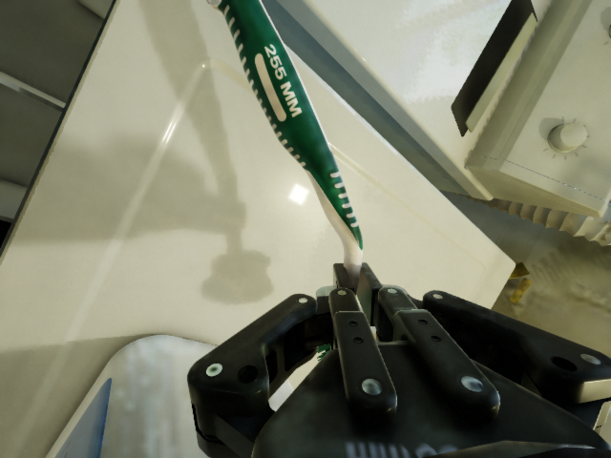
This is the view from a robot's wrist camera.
Query: Relative to pixel (105, 105), how far back does the dryer knob at (573, 136) sit? [m] Answer in JSON.
Result: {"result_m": 0.25}
Query: Relative to pixel (300, 398), how far back does pixel (188, 88) sit? [m] Answer in JSON.
Result: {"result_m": 0.10}
Query: Relative to pixel (44, 136), how far back does pixel (518, 238) sit? [m] Answer in JSON.
Result: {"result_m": 0.53}
Query: What is the distance between the camera and pixel (410, 15)? [m] Answer in JSON.
Result: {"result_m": 0.33}
